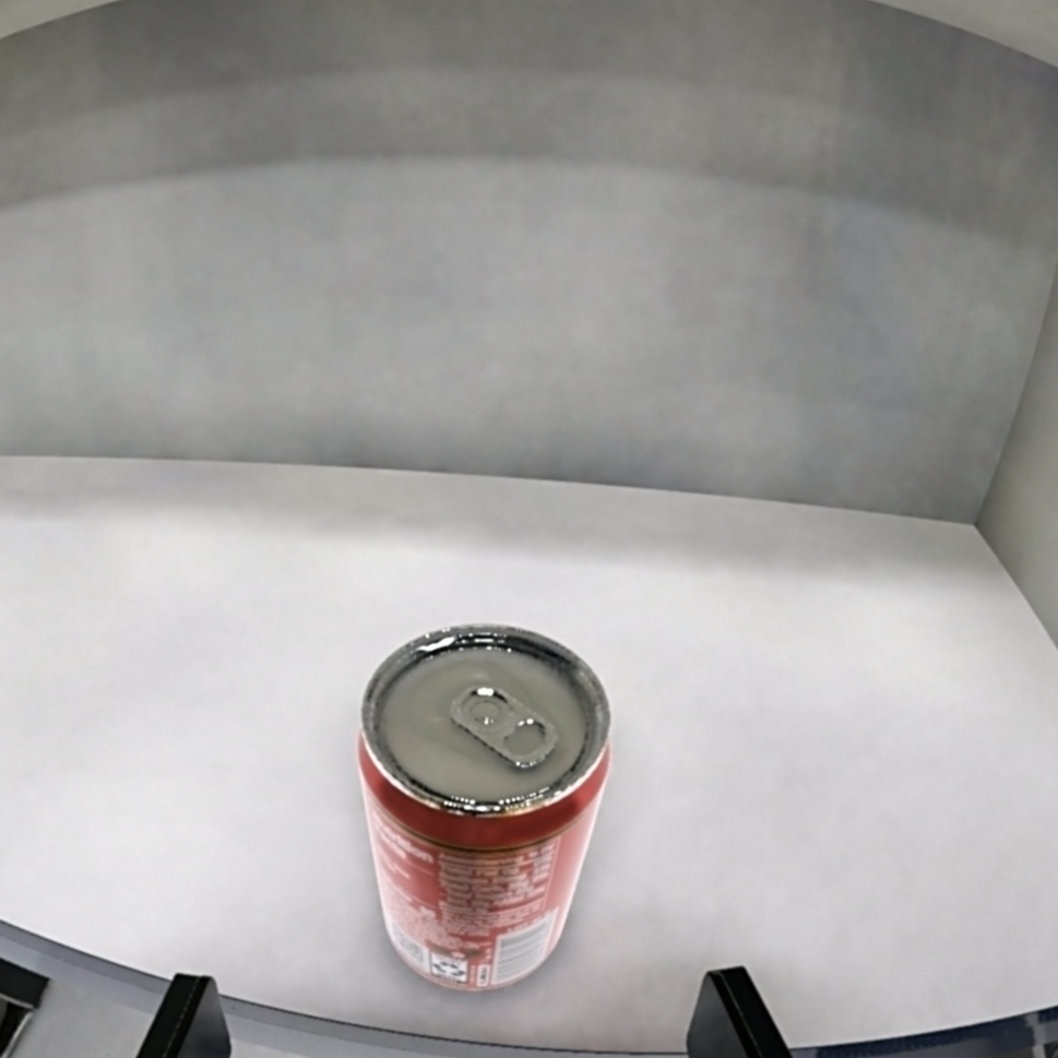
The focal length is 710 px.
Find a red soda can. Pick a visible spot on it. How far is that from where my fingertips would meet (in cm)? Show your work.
Where the fingertips would meet: pixel (463, 975), depth: about 11.8 cm
Red soda can: pixel (436, 747), depth: about 14.4 cm
Forward = object depth - fingertip depth = 14.4 - 11.8 = 2.6 cm
Right of the fingertips: about -0.5 cm
Down from the fingertips: about -3.9 cm
Straight-line distance = sqrt(forward^2 + right^2 + down^2) = sqrt(2.6^2 + (-0.5)^2 + (-3.9)^2) = 4.7 cm
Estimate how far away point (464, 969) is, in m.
0.17
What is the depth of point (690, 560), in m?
0.37
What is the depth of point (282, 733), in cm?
27.7
